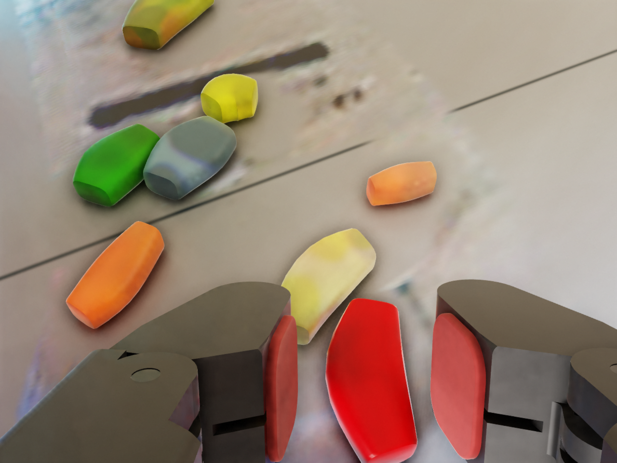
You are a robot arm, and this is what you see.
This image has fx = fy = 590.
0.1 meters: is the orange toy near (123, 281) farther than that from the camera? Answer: yes
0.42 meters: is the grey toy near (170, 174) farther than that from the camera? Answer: no
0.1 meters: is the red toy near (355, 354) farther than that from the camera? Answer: yes
